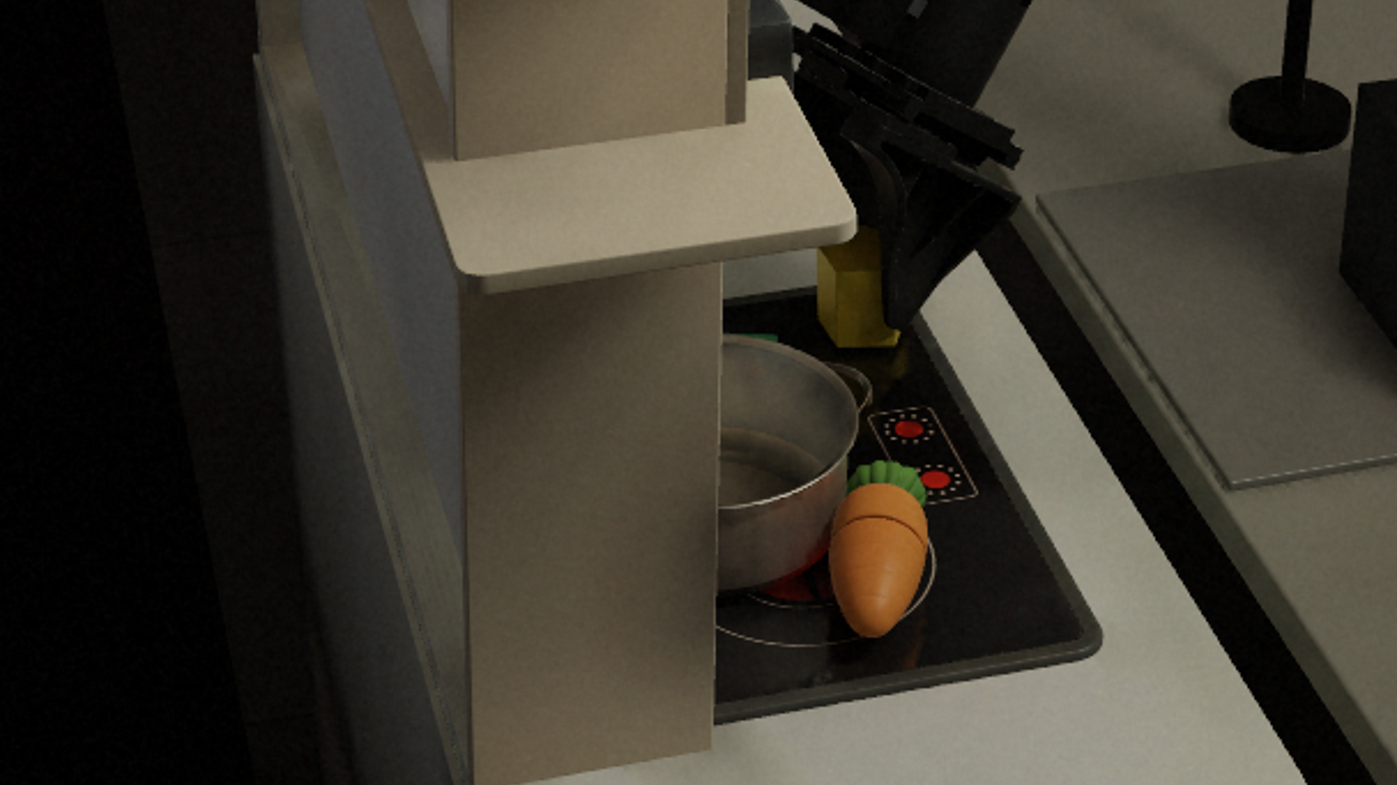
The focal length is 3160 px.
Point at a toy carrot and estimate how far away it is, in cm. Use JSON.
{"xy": [884, 549], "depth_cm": 121.1}
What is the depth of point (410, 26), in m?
1.097
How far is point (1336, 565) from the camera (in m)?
1.468
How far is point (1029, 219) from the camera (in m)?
1.742
